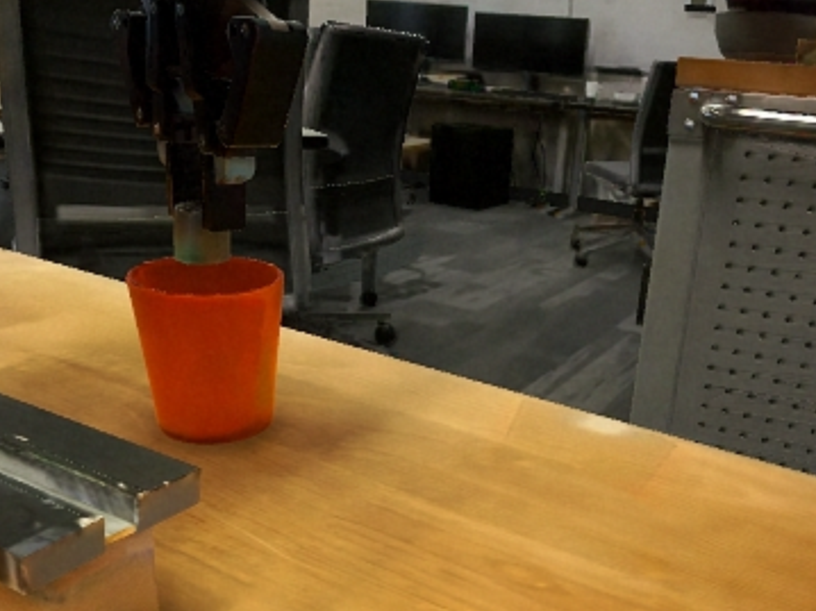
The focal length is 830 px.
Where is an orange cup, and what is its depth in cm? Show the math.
Location: (194, 310)
Edges: (143, 350), (276, 350)
Size in the image = 276 - 143 = 133 px
Actual size ≈ 6.5 cm
Depth = focal length · actual size / size in the image = 830 · 6.5 / 133 = 40.6 cm
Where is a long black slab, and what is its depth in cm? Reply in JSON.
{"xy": [53, 550], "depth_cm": 23.9}
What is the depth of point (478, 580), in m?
0.34
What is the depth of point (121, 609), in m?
0.27
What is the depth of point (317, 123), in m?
2.02
